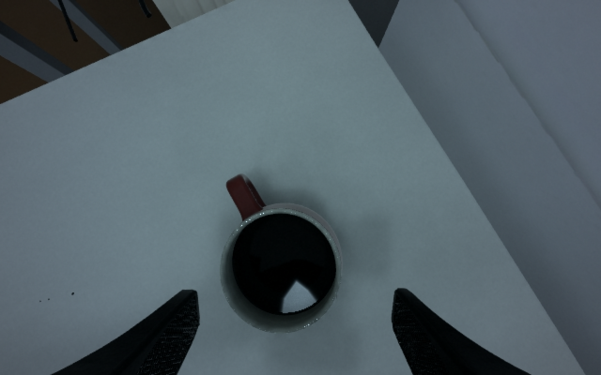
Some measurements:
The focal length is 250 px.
what's the real distance the spot at (69,267) to the spot at (429,258)
Give it in millimeters. -> Around 347 mm.
How far does the camera sit from the spot at (429,258)? Give it in millimeters. -> Around 241 mm.
Which has the larger distance to the camera, the spot at (116,90) or the spot at (284,210)? -> The spot at (116,90).
Distance of the spot at (226,65) from the lens? Give it in millimeters. -> Around 271 mm.
Checking: how far is the spot at (418,113) from my camera right now? Give it in millimeters. -> Around 262 mm.
What depth would a depth sensor at the camera report for the spot at (69,267)? Give it in millimeters. -> Around 241 mm.
